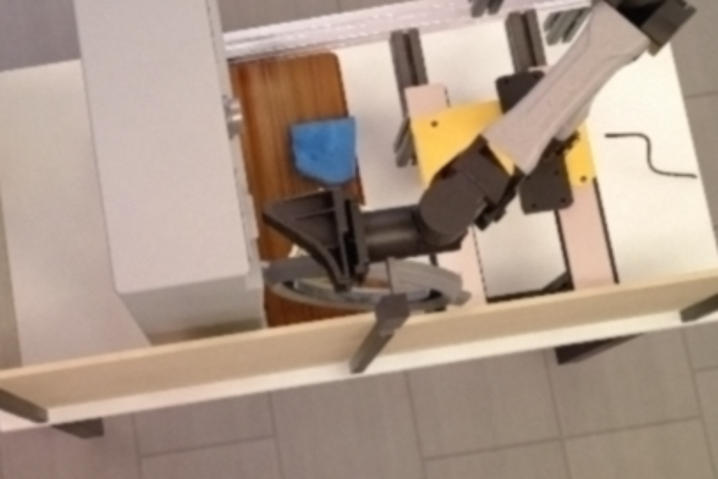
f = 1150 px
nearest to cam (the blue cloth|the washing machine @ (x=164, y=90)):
The washing machine
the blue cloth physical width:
0.09 metres
